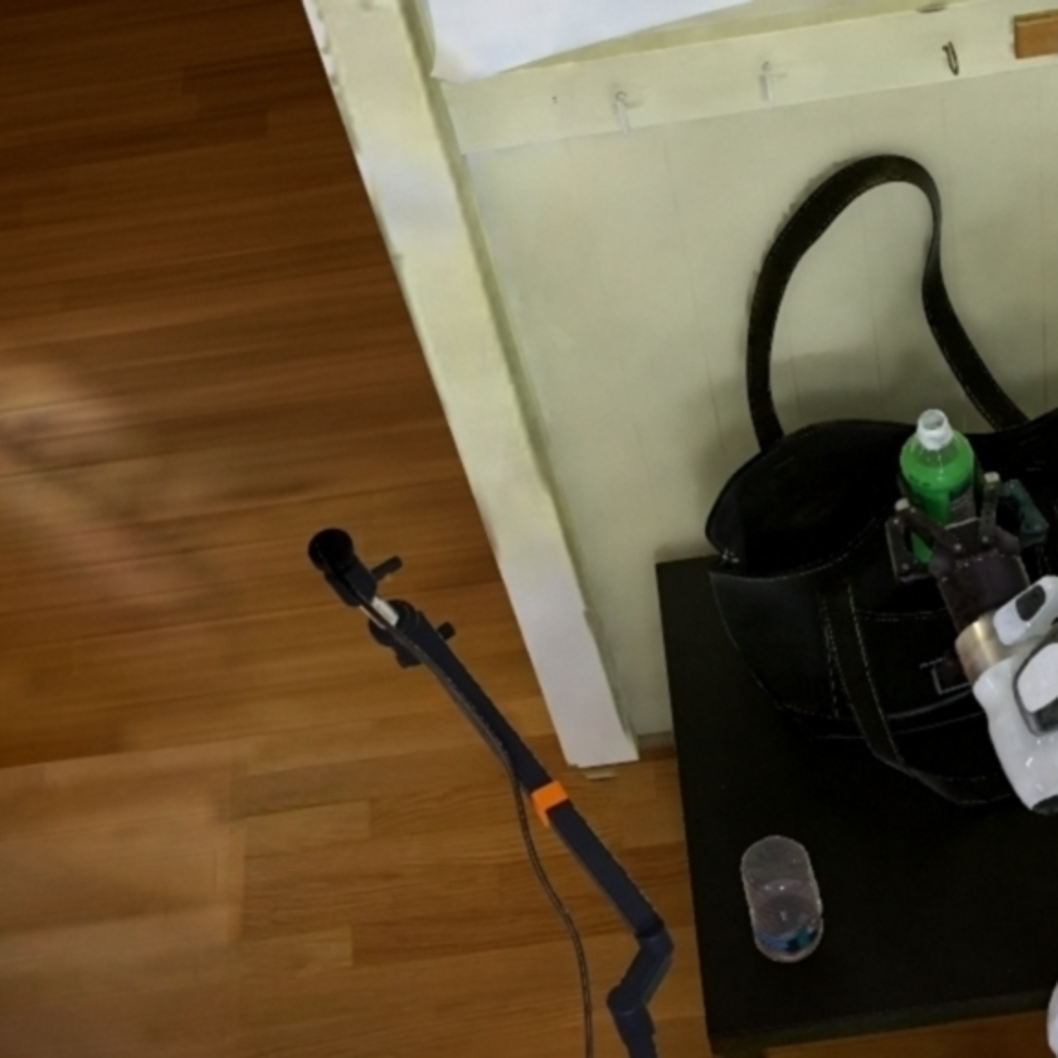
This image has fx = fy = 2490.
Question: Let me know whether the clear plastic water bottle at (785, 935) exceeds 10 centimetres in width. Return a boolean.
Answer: False

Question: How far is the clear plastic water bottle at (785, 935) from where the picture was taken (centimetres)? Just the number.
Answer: 233

